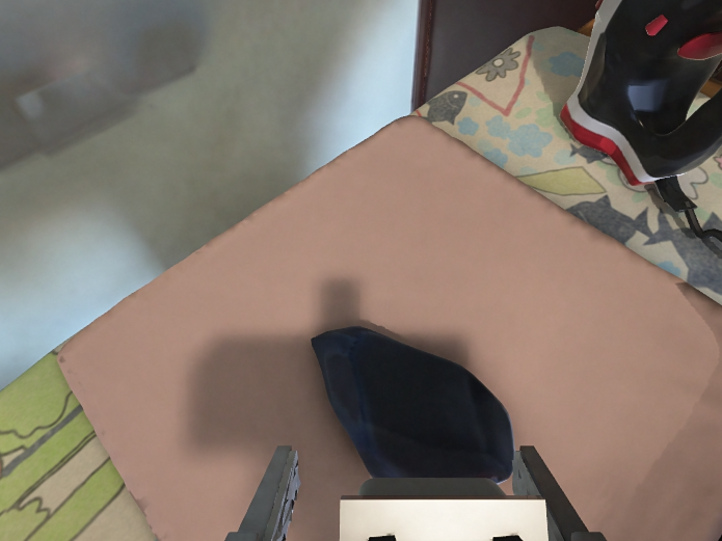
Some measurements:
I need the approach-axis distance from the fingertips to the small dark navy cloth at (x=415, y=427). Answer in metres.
Looks like 0.11m.
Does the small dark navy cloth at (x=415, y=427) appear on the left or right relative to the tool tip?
Right, judging by the image.
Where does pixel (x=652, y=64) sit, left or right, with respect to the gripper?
Easy: right.
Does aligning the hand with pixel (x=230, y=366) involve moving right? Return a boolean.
False
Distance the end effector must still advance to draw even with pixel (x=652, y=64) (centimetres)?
Approximately 23cm.
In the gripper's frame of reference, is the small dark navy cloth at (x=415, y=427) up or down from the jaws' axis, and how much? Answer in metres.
It's 0.05m down.
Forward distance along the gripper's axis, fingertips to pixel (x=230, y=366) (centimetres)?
16cm.
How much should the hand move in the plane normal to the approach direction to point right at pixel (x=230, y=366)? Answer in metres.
Shift 0.11m left and 0.04m down.
